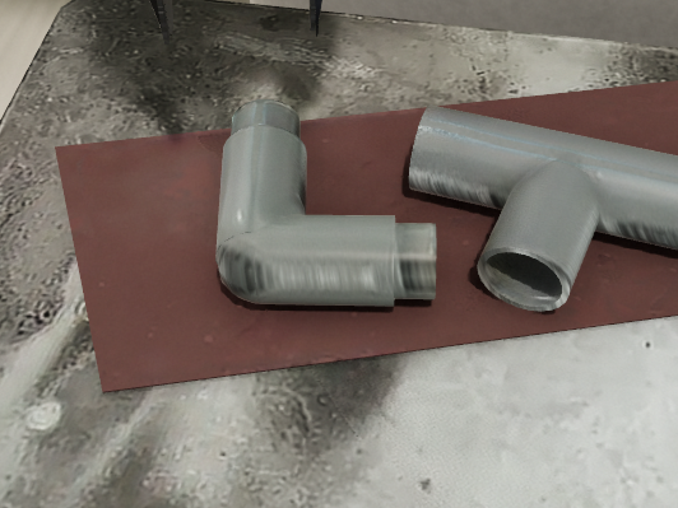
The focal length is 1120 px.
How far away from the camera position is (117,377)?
328mm

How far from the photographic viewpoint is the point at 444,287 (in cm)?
34.5

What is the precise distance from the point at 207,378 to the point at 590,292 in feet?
0.39

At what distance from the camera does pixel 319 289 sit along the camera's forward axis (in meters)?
0.33

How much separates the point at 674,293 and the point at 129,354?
164 millimetres

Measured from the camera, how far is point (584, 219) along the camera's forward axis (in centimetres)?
32.9

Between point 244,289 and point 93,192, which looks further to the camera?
point 93,192

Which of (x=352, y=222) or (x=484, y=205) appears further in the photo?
(x=484, y=205)

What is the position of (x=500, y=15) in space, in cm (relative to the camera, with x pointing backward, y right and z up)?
(-53.1, 7.6, 11.2)

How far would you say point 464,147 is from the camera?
0.34 meters

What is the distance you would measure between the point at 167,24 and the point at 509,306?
130 mm

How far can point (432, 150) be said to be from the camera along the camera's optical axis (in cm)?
34.6

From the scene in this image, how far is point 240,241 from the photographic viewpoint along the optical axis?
1.065 ft

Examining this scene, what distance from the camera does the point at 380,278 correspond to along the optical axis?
0.32 metres

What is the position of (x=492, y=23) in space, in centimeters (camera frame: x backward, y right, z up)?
(-53.6, 7.3, 11.0)

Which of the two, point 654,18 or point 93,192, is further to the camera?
point 654,18

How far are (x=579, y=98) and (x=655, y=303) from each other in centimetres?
8.8
